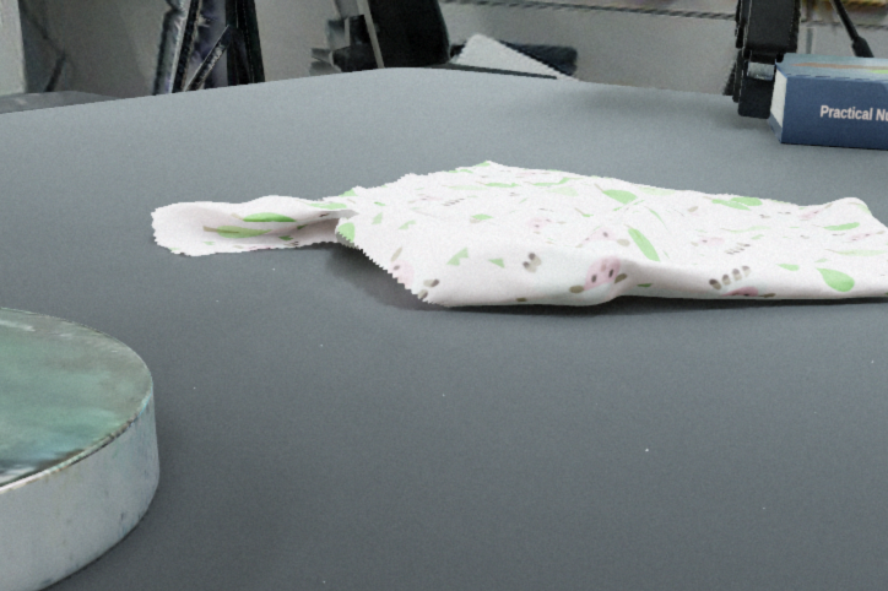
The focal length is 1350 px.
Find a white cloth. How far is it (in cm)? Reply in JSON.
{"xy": [617, 245], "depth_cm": 45.8}
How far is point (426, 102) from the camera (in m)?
0.957
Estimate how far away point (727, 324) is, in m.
0.425
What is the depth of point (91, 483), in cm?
23.9
